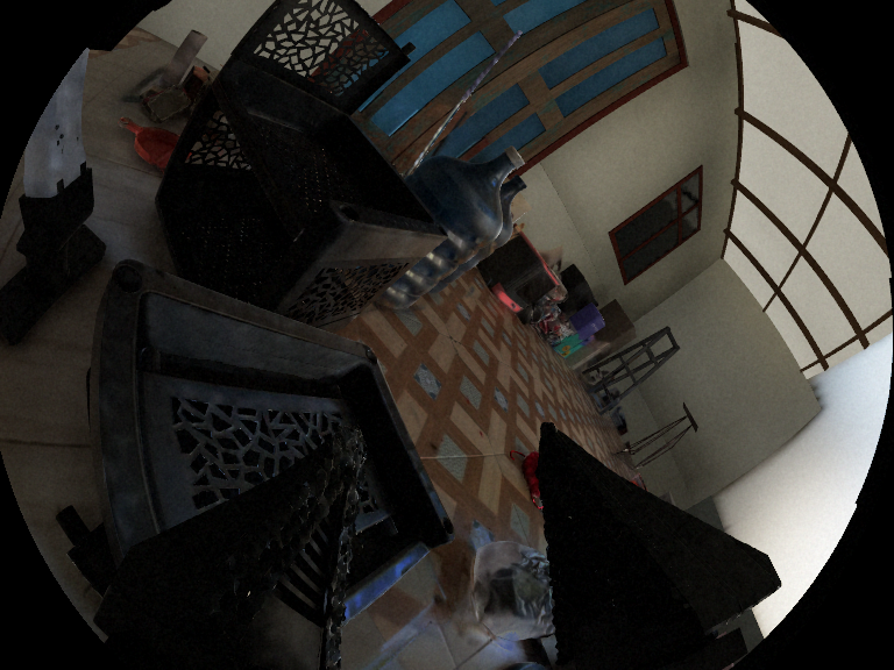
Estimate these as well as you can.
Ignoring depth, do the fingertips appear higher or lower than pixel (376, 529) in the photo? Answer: In the photo, the fingertips appear higher than pixel (376, 529).
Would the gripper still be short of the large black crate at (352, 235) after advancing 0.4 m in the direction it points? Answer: No
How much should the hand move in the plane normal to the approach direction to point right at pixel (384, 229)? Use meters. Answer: Aligning the claw with pixel (384, 229) in the gripper's own frame takes 0.069 m to the left and 0.032 m up.
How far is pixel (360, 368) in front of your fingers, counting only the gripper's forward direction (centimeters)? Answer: Close to 28.7 cm.
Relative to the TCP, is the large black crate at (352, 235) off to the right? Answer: No
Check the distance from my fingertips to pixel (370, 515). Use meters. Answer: I'd put it at 0.287 m.
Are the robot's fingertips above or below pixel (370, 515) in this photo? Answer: In the photo, the robot's fingertips are above pixel (370, 515).
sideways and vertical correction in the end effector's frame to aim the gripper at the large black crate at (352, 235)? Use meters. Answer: The gripper should go 0.091 m to the left and 0.034 m up.
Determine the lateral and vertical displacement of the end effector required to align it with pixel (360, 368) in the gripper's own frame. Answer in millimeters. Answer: The alignment correction needed for pixel (360, 368) in the gripper's frame is 128 mm to the left and 160 mm down.
